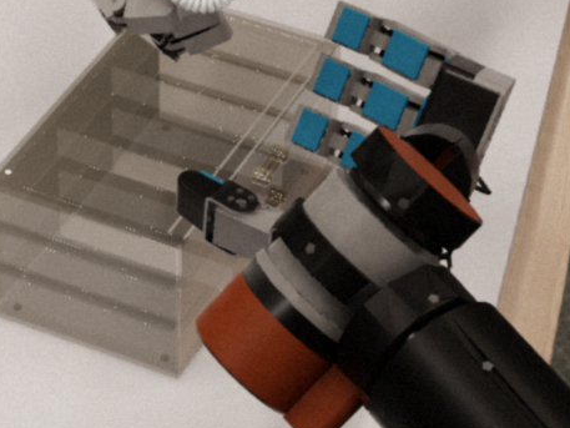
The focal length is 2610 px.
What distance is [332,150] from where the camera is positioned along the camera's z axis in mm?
1619

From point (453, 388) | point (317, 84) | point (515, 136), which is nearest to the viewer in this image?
point (453, 388)

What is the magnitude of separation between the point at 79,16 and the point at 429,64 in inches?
15.52

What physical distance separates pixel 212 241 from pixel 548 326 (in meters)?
0.30

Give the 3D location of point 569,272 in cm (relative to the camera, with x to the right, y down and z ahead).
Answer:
(29.0, 6.0, 266.1)

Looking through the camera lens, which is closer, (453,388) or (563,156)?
(453,388)

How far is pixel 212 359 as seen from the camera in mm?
1607

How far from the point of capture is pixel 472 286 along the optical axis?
1.67 m

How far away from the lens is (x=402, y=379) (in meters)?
1.17

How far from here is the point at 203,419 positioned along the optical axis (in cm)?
156.6

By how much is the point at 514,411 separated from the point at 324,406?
0.11 m

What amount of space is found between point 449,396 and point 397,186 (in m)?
0.10

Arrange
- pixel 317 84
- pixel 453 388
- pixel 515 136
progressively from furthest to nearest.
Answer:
1. pixel 515 136
2. pixel 317 84
3. pixel 453 388

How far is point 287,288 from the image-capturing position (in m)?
1.21

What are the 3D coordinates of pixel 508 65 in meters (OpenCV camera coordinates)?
(0.158, -0.105, 1.848)

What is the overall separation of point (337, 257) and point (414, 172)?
53 mm

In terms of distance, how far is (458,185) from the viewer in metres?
1.27

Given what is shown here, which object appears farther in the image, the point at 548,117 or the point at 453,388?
the point at 548,117

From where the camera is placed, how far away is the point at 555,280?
5.583ft

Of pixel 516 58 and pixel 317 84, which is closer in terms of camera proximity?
pixel 317 84

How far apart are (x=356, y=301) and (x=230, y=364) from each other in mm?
67

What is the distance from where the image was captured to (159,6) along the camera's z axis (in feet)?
5.20

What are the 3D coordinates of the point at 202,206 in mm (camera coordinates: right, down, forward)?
(-46, -4, 1448)
